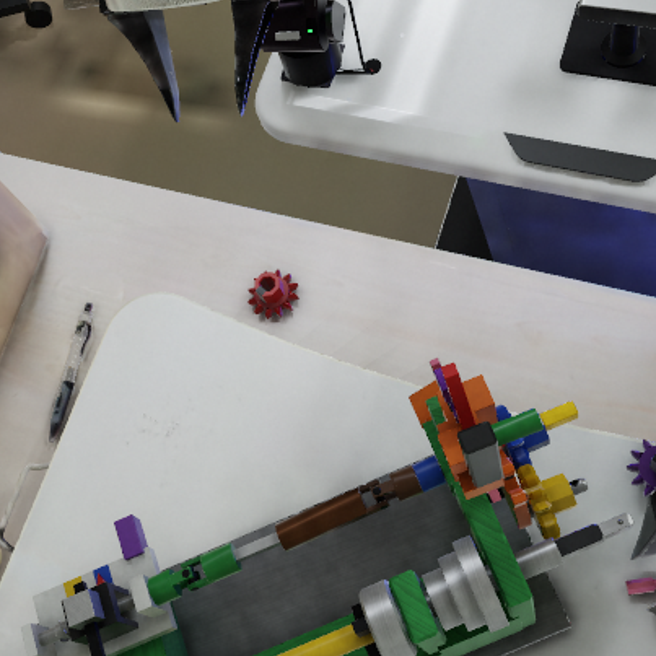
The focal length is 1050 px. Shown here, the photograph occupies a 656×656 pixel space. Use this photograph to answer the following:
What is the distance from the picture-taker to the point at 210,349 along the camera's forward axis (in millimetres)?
944

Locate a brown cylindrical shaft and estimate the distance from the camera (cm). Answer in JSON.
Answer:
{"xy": [399, 487], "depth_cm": 75.2}

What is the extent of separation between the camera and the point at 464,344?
96.0 centimetres

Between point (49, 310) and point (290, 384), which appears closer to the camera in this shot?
point (290, 384)

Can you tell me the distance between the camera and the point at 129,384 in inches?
37.26

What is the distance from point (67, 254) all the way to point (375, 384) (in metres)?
0.378

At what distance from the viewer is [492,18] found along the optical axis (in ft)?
3.444

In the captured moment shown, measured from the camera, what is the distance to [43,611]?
803mm

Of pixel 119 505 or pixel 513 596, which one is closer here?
pixel 513 596

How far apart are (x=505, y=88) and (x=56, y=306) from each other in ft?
1.626

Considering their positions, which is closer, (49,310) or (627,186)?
(627,186)

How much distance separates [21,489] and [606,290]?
0.572 meters

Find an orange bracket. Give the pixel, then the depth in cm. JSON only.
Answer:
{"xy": [479, 471], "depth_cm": 57.8}

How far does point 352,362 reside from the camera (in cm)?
97.5

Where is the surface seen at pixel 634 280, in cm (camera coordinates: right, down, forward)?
(41.5, -6.4, 143.3)

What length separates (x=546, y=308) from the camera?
95.7 cm

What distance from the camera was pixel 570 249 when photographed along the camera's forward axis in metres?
1.406

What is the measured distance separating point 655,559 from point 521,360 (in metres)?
0.214

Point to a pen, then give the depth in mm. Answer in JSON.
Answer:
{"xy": [78, 350], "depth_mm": 1026}

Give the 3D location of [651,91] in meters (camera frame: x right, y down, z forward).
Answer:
(0.303, -0.221, 0.986)
